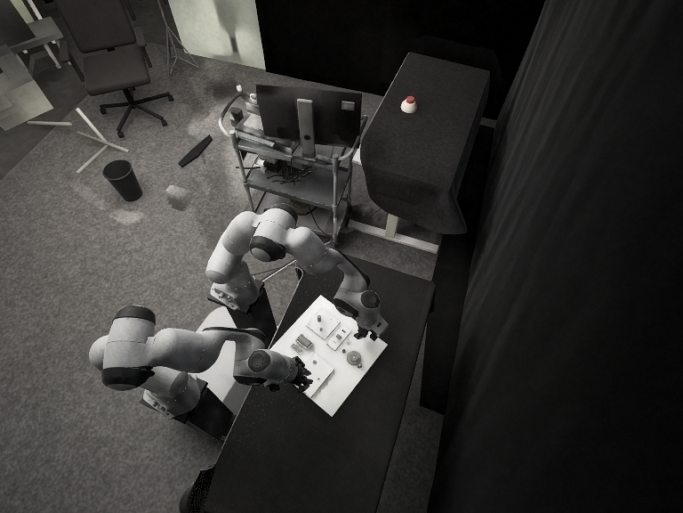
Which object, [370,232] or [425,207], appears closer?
[425,207]

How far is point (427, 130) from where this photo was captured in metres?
2.585

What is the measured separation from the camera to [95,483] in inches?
85.68

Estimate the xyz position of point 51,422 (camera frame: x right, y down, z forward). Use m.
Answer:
(-1.658, 0.947, 2.333)

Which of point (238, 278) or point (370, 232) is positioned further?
point (370, 232)

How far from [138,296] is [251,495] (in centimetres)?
177.0

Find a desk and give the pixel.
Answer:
[410, 187]

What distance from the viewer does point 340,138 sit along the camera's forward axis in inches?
89.54

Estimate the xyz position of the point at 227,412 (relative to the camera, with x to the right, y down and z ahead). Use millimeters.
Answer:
(-560, 764, 2001)

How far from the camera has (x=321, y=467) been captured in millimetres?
1528

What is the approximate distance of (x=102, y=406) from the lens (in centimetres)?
238.5

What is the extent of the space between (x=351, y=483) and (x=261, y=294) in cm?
87.7

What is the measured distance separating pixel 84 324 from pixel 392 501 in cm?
217.3

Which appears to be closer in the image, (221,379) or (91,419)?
(221,379)

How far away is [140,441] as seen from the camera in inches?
90.12

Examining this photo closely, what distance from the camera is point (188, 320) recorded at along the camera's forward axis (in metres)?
2.683

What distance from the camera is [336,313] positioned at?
6.087ft

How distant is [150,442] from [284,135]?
73.85 inches
